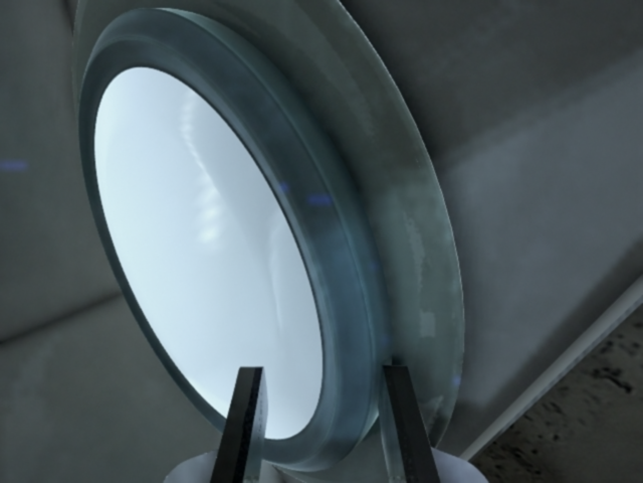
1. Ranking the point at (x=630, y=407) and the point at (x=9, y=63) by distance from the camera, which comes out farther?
point at (x=9, y=63)
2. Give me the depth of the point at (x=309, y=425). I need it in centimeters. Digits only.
13.5
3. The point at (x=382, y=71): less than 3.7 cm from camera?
Nope
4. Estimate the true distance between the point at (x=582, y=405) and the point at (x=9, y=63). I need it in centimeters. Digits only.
33.8
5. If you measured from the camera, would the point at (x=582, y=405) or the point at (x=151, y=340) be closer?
point at (x=582, y=405)
